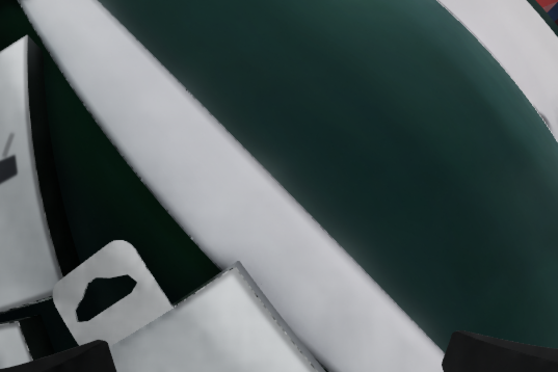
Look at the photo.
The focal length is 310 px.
Question: What is the full left/right, up/down, forward/back move of the jaws toward the spot at pixel (31, 188), in centimetres? Answer in a sentence.
Answer: The TCP reaches the spot at pixel (31, 188) after a tool-frame translation of 10.2 cm to the left, 4.2 cm up and 3.8 cm forward.

